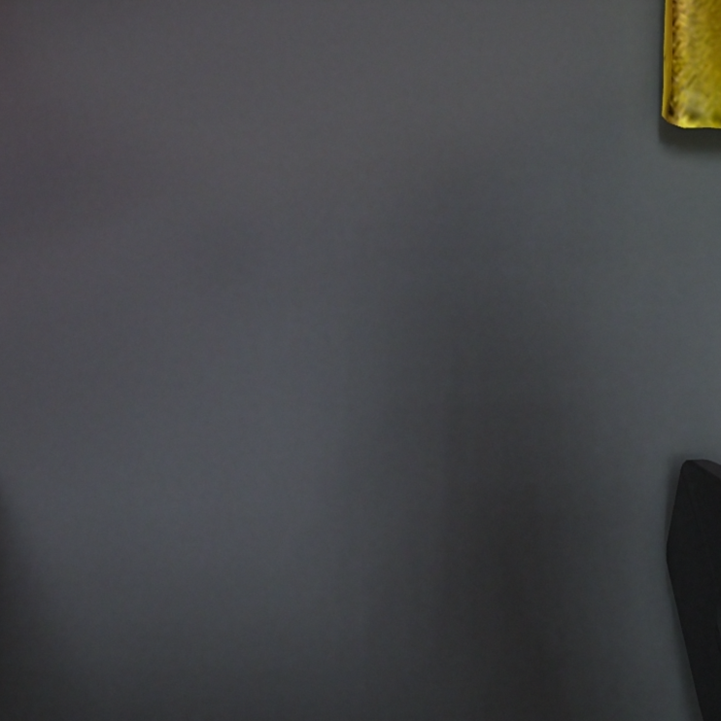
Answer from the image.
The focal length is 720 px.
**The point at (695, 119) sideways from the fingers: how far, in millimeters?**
45 millimeters right

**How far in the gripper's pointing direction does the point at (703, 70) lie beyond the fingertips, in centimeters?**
2.6 centimeters

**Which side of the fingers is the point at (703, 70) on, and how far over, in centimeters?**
4.6 centimeters right

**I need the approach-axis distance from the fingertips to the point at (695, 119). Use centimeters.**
2.4 centimeters

